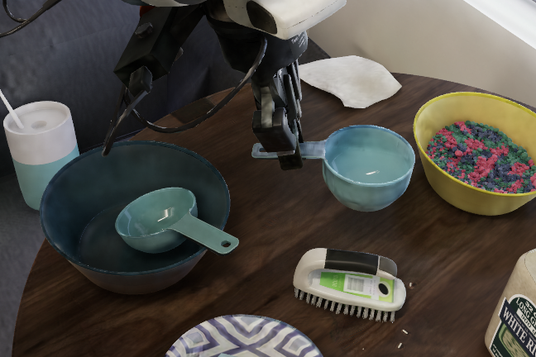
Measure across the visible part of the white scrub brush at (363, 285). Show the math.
Actual size ≈ 10.8 cm
Edge pixels: (294, 272), (405, 293)
Size in pixels = sqrt((405 - 294)^2 + (293 - 272)^2) = 113 px
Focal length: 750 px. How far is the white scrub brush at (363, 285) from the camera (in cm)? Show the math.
Distance from the camera = focal length * actual size / size in pixels = 750 * 10.8 / 113 = 71.7 cm
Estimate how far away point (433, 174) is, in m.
0.829
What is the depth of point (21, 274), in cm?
150.6
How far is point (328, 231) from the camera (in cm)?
80.5
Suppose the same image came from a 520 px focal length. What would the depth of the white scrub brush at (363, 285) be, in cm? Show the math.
Distance from the camera = focal length * actual size / size in pixels = 520 * 10.8 / 113 = 49.7 cm
